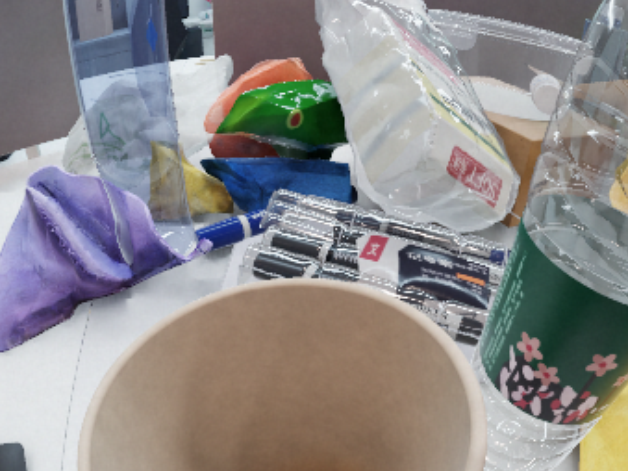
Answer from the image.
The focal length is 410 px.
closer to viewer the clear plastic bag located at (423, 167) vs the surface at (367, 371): surface at (367, 371)
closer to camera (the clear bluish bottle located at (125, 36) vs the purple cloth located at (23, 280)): clear bluish bottle
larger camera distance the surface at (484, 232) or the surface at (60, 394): surface at (484, 232)
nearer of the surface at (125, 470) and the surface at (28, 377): surface at (125, 470)
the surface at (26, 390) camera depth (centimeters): 19.3
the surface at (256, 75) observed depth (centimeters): 34.5
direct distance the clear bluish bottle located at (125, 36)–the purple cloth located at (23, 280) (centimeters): 19.2
